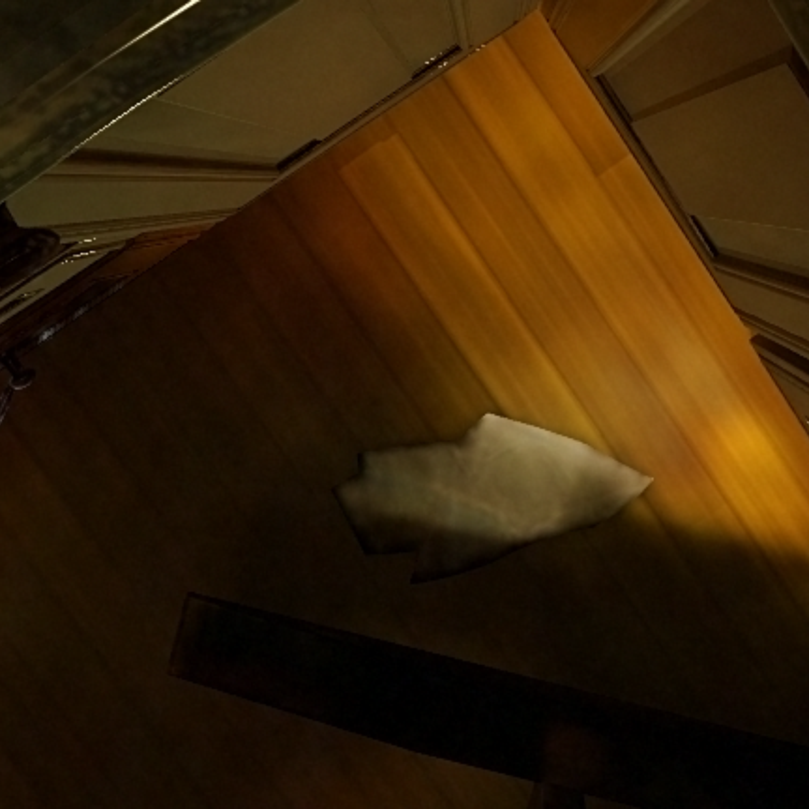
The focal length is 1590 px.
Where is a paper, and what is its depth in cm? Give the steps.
Pixel: (485, 489)
Endpoints: (352, 530), (604, 454)
Size in the image = √((604 − 352)² + (530 − 454)²) = 263 px
True size ≈ 22.0 cm
Depth = focal length × true size ÷ size in the image = 1590 × 22.0 ÷ 263 = 133.0 cm
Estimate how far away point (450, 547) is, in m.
1.332
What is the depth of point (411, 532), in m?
1.331
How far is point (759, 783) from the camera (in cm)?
122.8
